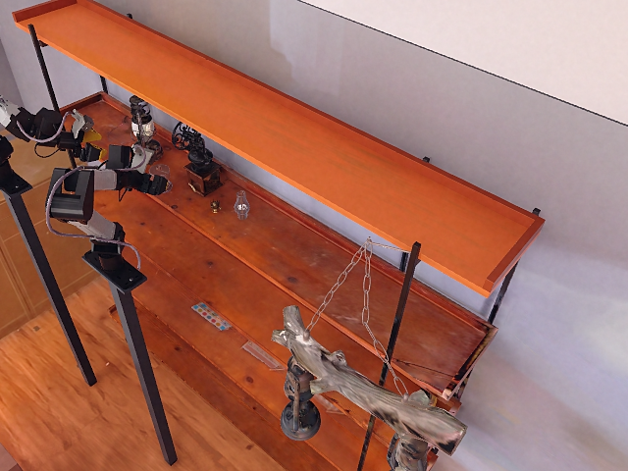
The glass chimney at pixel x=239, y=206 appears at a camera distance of 1.81 m.
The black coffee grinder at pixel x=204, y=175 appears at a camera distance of 1.88 m.
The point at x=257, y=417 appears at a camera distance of 2.64 m.
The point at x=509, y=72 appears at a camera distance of 1.16 m.
